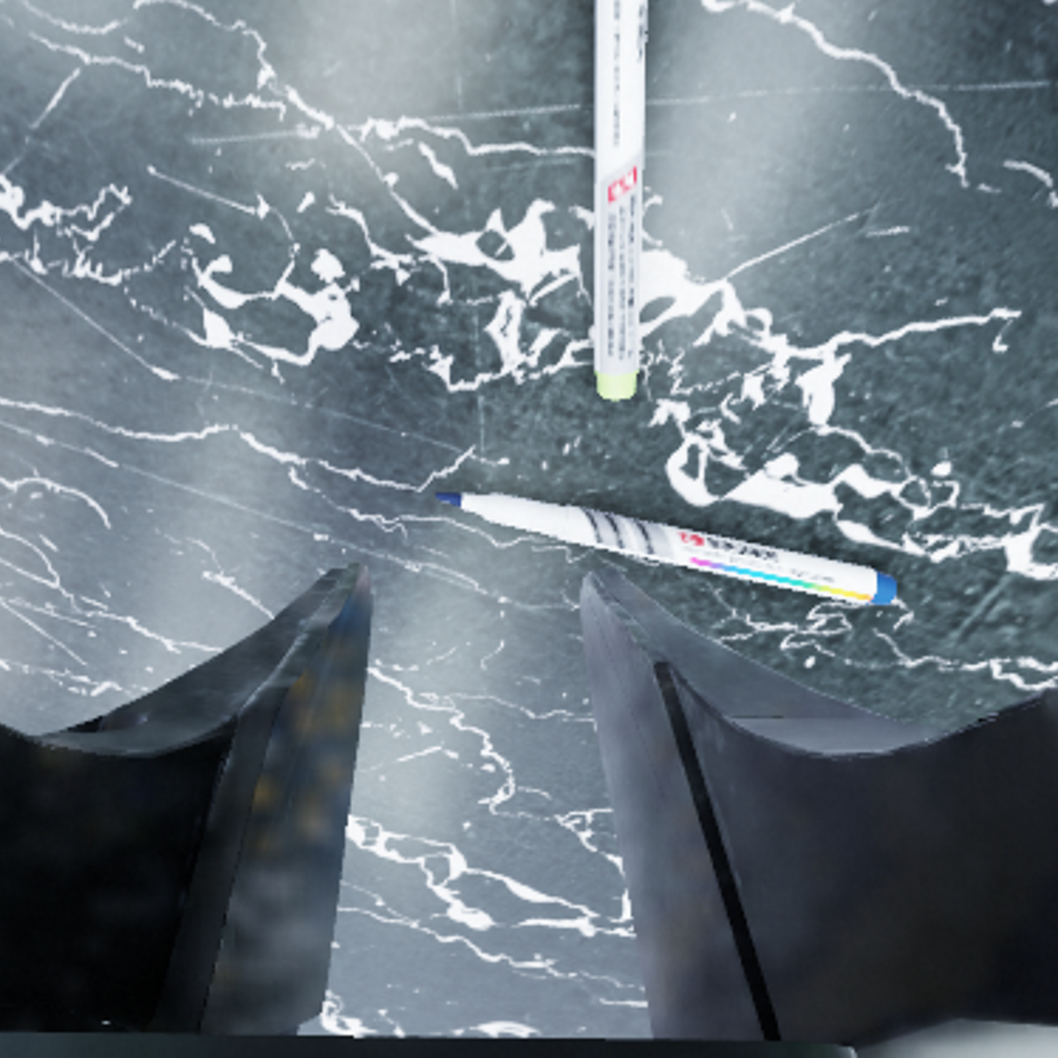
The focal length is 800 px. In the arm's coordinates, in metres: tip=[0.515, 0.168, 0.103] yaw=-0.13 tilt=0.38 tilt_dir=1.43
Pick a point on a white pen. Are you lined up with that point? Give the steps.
White pen: at (618, 43)
Spot straight below the gripper: (468, 381)
Offset right in the picture ~ 0.032 m
Offset up in the picture ~ 0.076 m
Picture right, in the arm's axes = (cos(yaw), sin(yaw)) = (cos(-0.13), sin(-0.13)) = (0.992, -0.130)
Picture up, in the arm's axes = (-sin(yaw), cos(yaw)) = (0.130, 0.992)
Move = offset right * picture right + offset up * picture up = 0.032 * (0.992, -0.130) + 0.076 * (0.130, 0.992) = (0.042, 0.071) m
New position = tip + move = (0.515, 0.168) + (0.042, 0.071) = (0.557, 0.239) m
Length of the move = sqrt(0.042**2 + 0.071**2) = 0.082 m
Lined up (within 0.02 m)? 0.082 >= 0.02, so no
